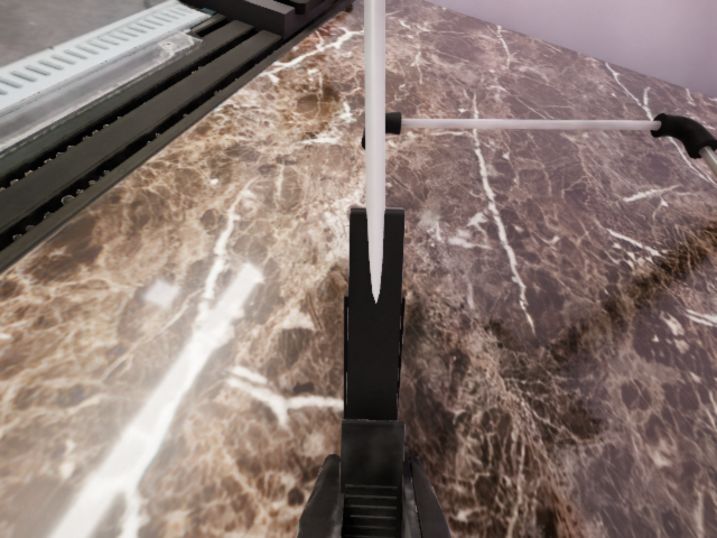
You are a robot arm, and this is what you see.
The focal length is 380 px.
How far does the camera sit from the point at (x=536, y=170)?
12.4 in

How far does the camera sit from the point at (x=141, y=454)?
5.3 in

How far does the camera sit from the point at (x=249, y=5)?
14.6 in

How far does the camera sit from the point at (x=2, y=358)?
5.7 in

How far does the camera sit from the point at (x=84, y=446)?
5.2 in

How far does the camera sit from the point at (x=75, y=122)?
9.4 in

